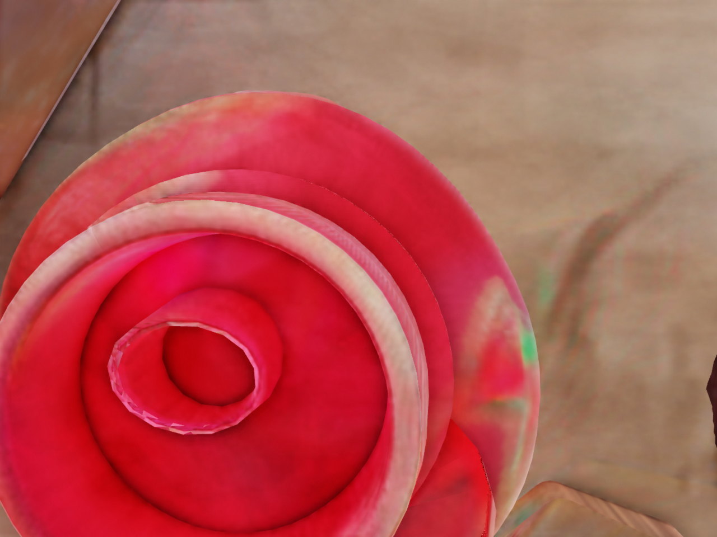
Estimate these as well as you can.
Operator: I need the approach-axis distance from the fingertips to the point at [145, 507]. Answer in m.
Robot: Roughly 0.013m.
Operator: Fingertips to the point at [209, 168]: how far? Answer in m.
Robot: Roughly 0.049m.
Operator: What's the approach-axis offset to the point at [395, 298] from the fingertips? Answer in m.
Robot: Roughly 0.018m.
